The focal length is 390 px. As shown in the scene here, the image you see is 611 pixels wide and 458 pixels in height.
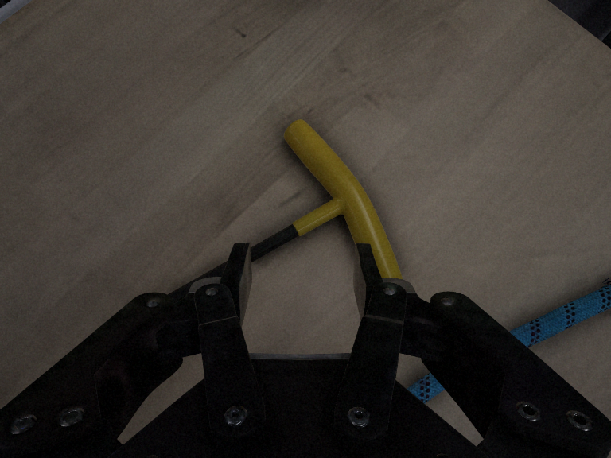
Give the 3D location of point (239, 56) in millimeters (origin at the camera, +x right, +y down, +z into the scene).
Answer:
(-49, -129, 293)

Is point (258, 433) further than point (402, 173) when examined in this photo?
No

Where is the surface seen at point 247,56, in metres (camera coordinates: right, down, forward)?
(-0.043, -0.130, 0.293)

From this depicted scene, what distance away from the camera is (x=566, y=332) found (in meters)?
0.256

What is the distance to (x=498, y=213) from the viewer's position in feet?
0.893

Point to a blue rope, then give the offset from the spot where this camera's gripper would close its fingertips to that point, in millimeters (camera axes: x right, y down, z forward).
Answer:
[535, 335], offset (145, 52, 61)

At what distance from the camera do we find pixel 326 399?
0.095 meters

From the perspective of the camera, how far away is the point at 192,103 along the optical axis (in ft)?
0.932

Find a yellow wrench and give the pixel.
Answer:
(360, 215)

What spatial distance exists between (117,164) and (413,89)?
0.221 metres

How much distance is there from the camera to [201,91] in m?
0.286

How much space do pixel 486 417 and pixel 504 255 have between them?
0.181 m

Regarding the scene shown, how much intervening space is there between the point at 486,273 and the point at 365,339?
189 mm

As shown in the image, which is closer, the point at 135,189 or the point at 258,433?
the point at 258,433

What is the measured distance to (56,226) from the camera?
0.263 metres

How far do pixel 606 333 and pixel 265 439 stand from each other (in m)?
0.270

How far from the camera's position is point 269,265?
0.261 metres

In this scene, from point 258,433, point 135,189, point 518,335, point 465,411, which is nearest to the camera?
point 258,433

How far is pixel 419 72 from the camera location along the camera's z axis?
0.293 metres
